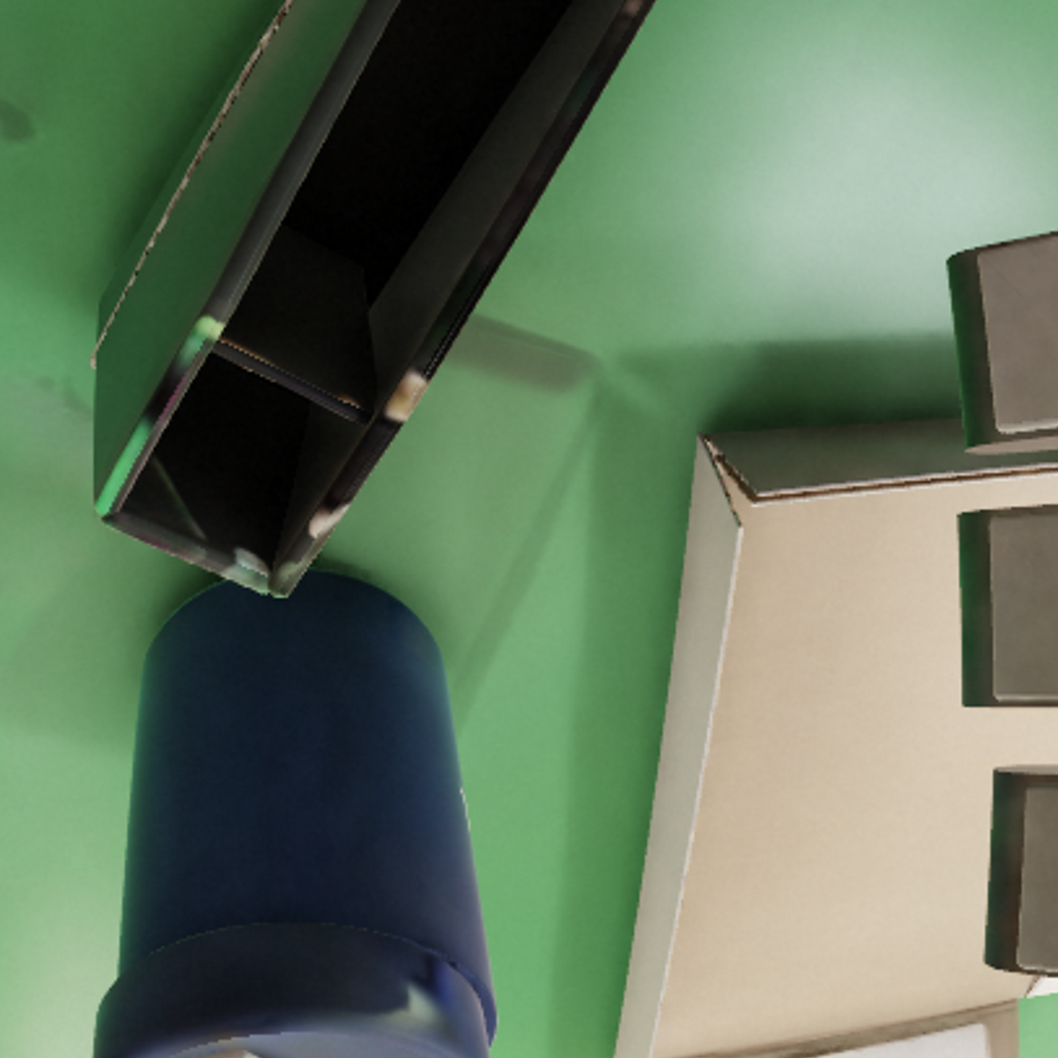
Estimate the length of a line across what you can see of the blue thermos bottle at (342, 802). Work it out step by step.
True size ~ 7.9 cm
Endpoints: (130, 787), (467, 812)
Apparent size = sqrt((467 - 130)**2 + (812 - 787)**2) = 338 px
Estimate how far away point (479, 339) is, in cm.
29.8
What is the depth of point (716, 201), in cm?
28.2
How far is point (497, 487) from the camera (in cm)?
32.4
